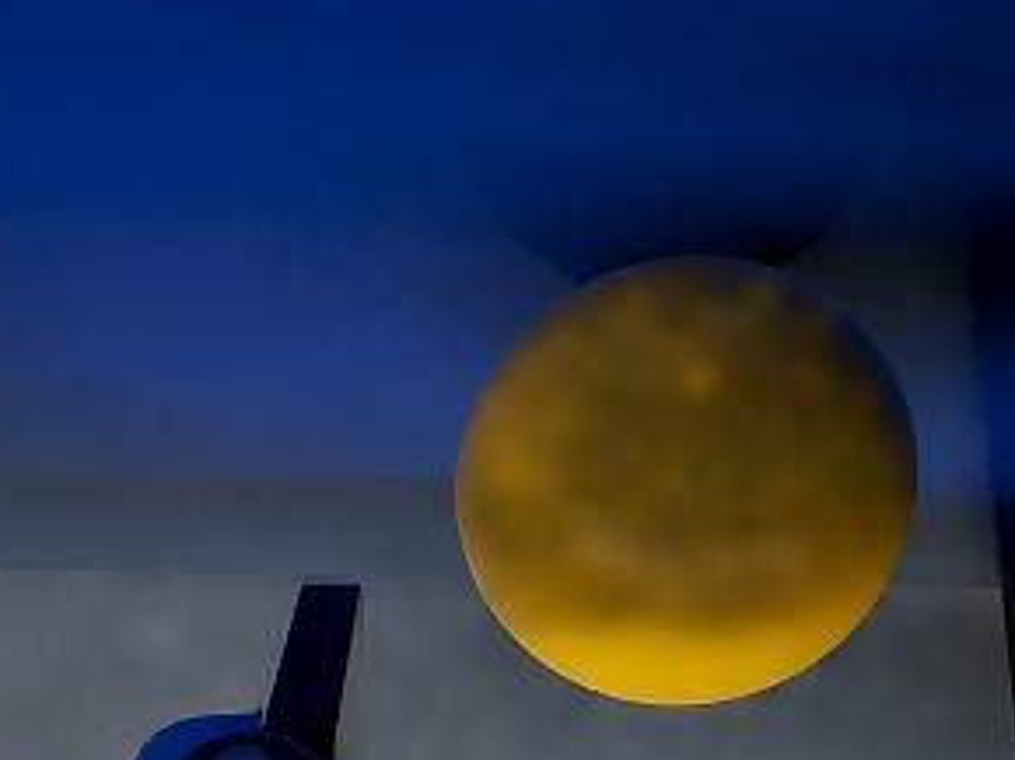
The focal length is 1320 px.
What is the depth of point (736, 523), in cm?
15.1
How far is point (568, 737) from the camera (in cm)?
40.8
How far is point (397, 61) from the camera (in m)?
0.134
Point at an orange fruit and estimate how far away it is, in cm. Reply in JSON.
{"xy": [764, 478], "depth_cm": 15.1}
